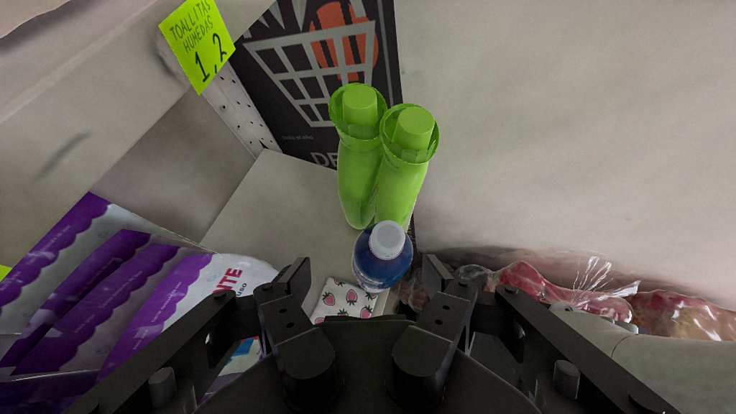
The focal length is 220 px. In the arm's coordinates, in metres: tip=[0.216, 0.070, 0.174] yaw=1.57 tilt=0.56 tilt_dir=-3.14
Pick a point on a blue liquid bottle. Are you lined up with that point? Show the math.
Blue liquid bottle: at (376, 271)
Going straight down, the gripper lands at: (368, 282)
Error right in the picture ≈ 0.009 m
Error up in the picture ≈ 0.006 m
Picture right, in the arm's axes = (cos(yaw), sin(yaw)) = (cos(1.57), sin(1.57)) = (0.001, 1.000)
Picture up, in the arm's axes = (-sin(yaw), cos(yaw)) = (-1.000, 0.001)
Move = error right · picture right + error up · picture up = 0.009 · (0.001, 1.000) + 0.006 · (-1.000, 0.001) = (-0.006, 0.009) m
Goal = tip + move = (0.216, 0.070) + (-0.006, 0.009) = (0.210, 0.079) m
Distance to move = √((-0.006)² + 0.009²) = 0.011 m
Lined up (within 0.02 m)? 0.011 < 0.02, so yes
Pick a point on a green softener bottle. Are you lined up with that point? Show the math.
Green softener bottle: at (395, 198)
Going straight down, the gripper lands at: (368, 282)
Error right in the picture ≈ 0.037 m
Error up in the picture ≈ 0.096 m
Picture right, in the arm's axes = (cos(yaw), sin(yaw)) = (cos(1.57), sin(1.57)) = (0.001, 1.000)
Picture up, in the arm's axes = (-sin(yaw), cos(yaw)) = (-1.000, 0.001)
Move = error right · picture right + error up · picture up = 0.037 · (0.001, 1.000) + 0.096 · (-1.000, 0.001) = (-0.096, 0.037) m
Goal = tip + move = (0.216, 0.070) + (-0.096, 0.037) = (0.120, 0.107) m
Distance to move = √((-0.096)² + 0.037²) = 0.103 m
Lined up (within 0.02 m)? 0.103 ≥ 0.02, so no
